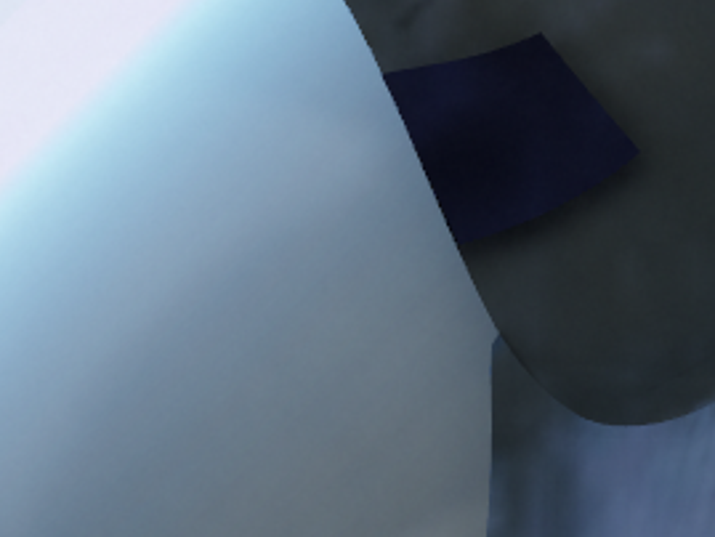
The surface at 647,224 farther than the surface at 543,506 by (cm)?

6.7

Estimate the distance between the camera and the surface at 596,261. Use cm.

32.7

What's the camera depth reading for the surface at 660,498 (cm)?

23.1

The surface at 543,1 closer than the surface at 516,376? Yes or no?

No.

depth of the surface at 477,25
Use cm.

36.1

Distance, the surface at 660,498 to the surface at 516,376 (cm)?

6.5

